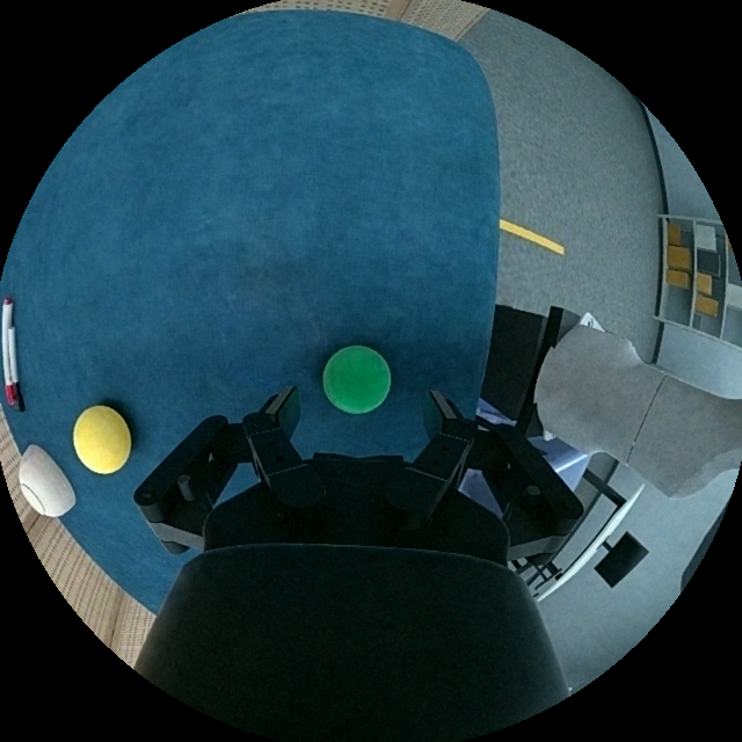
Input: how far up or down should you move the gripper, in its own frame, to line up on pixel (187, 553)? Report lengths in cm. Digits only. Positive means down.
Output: 26.6
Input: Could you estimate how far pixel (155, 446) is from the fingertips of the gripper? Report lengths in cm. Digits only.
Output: 22.4
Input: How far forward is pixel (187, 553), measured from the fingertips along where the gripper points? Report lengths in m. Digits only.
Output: 0.019
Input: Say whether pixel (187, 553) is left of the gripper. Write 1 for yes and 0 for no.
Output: 1
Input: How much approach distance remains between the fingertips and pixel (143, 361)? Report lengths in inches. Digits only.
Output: 1.0
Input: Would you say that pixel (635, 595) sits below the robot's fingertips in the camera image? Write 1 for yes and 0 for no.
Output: 1
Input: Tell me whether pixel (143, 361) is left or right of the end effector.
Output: left
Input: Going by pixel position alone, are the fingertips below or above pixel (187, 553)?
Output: above
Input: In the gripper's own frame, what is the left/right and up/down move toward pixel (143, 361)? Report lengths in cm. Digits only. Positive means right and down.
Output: (-19.4, -2.1)
